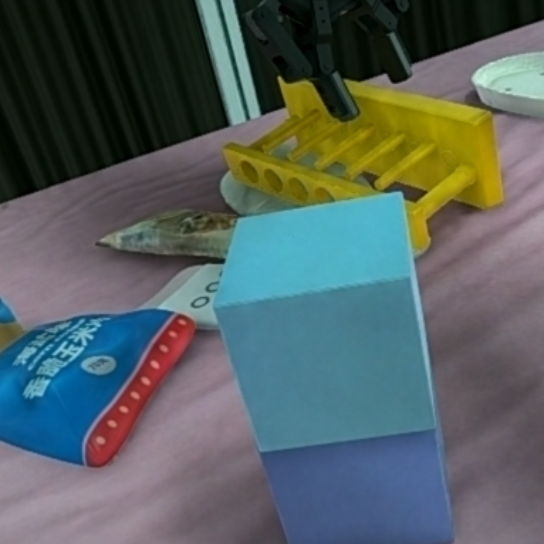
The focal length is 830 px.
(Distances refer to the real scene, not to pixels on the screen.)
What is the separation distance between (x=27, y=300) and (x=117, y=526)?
289mm

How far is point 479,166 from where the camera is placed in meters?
0.584

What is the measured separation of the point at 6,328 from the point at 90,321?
0.175 feet

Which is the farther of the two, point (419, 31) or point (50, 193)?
point (419, 31)

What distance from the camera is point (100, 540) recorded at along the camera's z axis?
1.316 feet

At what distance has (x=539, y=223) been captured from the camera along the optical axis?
571 millimetres

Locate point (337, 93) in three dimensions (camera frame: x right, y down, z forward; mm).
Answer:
(49, -133, 624)

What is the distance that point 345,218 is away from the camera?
0.329m

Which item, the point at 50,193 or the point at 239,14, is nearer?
the point at 50,193

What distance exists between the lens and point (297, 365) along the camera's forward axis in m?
0.302

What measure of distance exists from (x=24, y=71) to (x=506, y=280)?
0.810 m

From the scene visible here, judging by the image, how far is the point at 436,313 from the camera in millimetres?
503

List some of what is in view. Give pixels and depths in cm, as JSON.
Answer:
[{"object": "brown snack bag", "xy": [185, 239], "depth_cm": 62.4}, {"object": "purple cube", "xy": [385, 479], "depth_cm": 32.9}, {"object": "light blue cube", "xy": [286, 286], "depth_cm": 29.2}, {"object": "blue snack bag", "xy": [114, 372], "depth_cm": 49.1}, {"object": "yellow plastic rack", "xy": [405, 129], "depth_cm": 62.4}, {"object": "white plastic tray", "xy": [520, 78], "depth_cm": 81.9}]

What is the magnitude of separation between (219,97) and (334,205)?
106.3 cm

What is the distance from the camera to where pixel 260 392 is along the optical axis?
309 millimetres

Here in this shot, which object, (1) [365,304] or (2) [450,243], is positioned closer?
(1) [365,304]

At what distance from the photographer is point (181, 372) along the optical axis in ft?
1.684

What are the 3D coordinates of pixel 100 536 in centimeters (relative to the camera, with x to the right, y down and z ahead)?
(-8.3, 12.9, 40.4)
